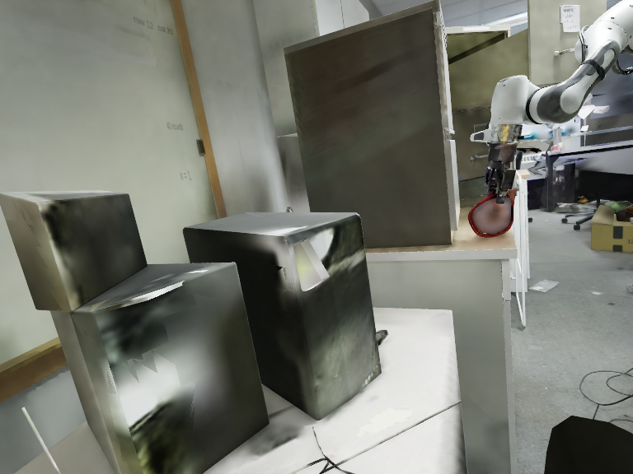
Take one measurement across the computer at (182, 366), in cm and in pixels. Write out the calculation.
Actual size ≈ 34.0 cm
Endpoints: (80, 400), (252, 343)
Size in pixels = √((252 - 80)² + (400 - 343)²) = 181 px
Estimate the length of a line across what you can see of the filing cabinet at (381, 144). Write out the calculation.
Actual size ≈ 67.8 cm
Endpoints: (362, 23), (398, 247)
Size in pixels = √((398 - 362)² + (247 - 23)²) = 227 px
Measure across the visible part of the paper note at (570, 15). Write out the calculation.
Actual size ≈ 7.8 cm
Endpoints: (570, 6), (571, 31)
Size in pixels = √((571 - 570)² + (31 - 6)²) = 25 px
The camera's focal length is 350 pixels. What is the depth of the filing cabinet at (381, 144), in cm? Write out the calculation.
Distance from the camera = focal length · actual size / size in pixels = 350 · 67.8 / 227 = 104.5 cm
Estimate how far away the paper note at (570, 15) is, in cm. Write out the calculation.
Distance from the camera = focal length · actual size / size in pixels = 350 · 7.8 / 25 = 109.2 cm
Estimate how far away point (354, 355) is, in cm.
71.5
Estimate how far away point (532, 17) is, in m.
1.113
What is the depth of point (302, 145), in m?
1.184
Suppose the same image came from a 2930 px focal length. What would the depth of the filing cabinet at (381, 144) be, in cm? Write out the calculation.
Distance from the camera = focal length · actual size / size in pixels = 2930 · 67.8 / 227 = 875.1 cm
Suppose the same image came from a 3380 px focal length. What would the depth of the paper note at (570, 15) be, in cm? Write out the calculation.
Distance from the camera = focal length · actual size / size in pixels = 3380 · 7.8 / 25 = 1054.6 cm
